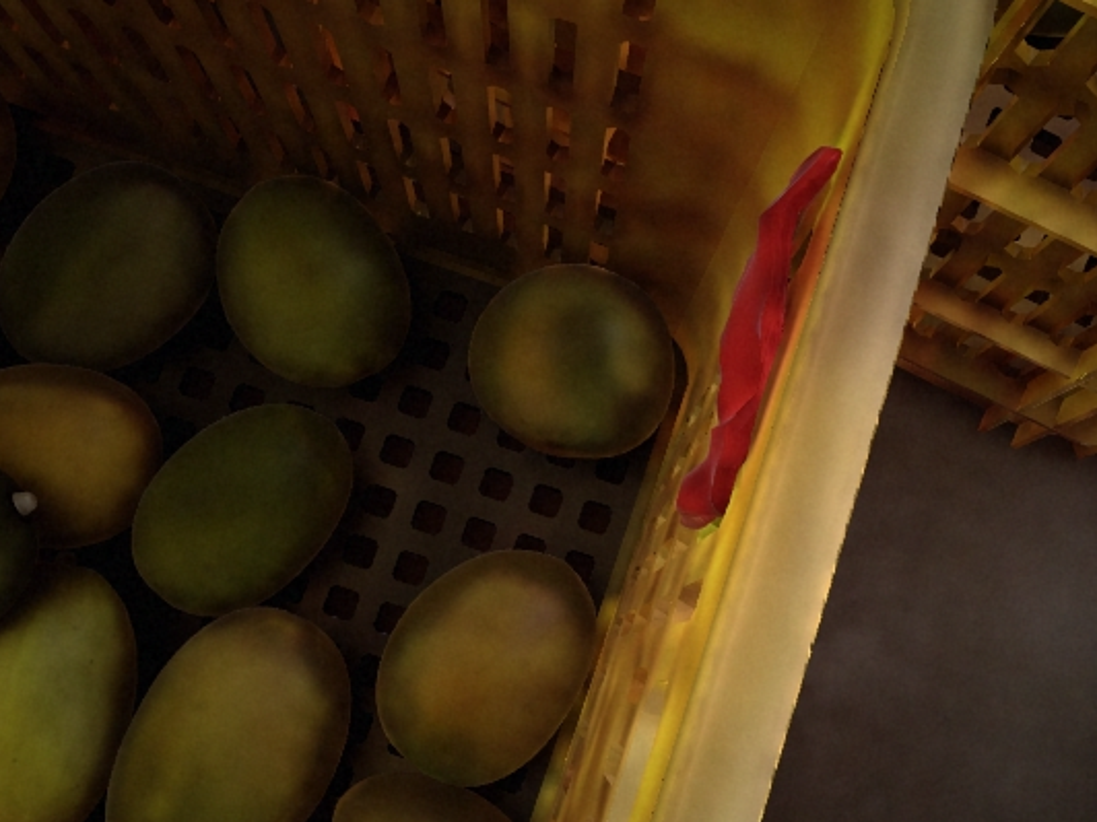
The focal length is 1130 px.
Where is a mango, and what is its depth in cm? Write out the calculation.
Position in the image: (570, 367)
Edges: (468, 360), (674, 360)
Size in pixels = 674 - 468 = 206 px
Physical size: about 6.8 cm
Depth = focal length * physical size / size in pixels = 1130 * 6.8 / 206 = 37.3 cm
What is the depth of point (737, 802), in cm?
15.3
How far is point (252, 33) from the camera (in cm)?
29.4
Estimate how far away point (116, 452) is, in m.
0.35
